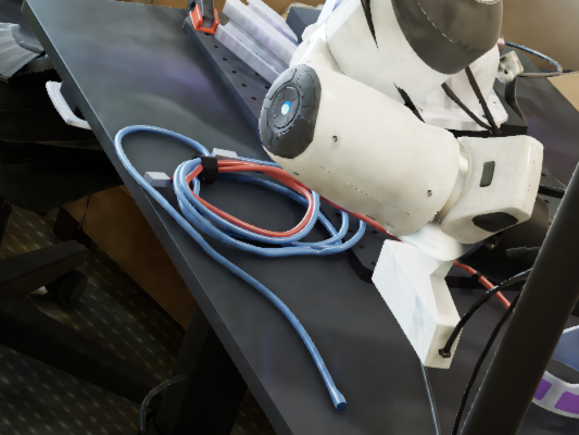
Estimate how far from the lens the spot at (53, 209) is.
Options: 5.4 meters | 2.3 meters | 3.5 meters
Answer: 2.3 meters
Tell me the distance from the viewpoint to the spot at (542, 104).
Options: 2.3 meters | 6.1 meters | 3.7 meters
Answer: 2.3 meters
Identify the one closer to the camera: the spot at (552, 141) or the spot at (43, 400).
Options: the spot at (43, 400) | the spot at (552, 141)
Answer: the spot at (552, 141)
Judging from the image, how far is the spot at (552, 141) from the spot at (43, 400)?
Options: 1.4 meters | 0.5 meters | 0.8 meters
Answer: 0.8 meters
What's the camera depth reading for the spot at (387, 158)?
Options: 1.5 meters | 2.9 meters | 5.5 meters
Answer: 1.5 meters
